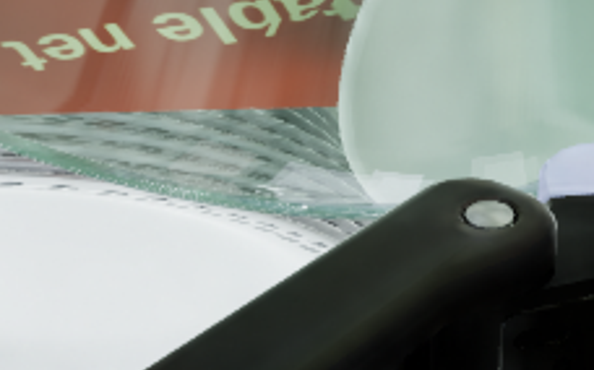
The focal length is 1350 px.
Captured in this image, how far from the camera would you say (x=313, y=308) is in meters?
0.108

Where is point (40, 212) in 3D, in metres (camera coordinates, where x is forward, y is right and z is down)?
(0.441, -0.082, 0.009)

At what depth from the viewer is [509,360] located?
0.390ft

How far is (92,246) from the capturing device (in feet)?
1.541

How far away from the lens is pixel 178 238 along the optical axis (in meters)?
0.463

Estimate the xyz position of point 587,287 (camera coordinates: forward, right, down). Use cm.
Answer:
(11.9, 2.6, 0.9)

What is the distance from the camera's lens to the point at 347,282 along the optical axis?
0.365 ft

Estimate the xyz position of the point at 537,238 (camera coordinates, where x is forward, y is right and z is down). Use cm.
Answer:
(11.7, 2.1, 0.5)

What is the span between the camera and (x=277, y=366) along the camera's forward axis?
10.2 centimetres

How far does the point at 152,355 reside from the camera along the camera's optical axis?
0.577 metres

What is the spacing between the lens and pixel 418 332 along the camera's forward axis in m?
0.110

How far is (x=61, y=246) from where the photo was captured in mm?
470
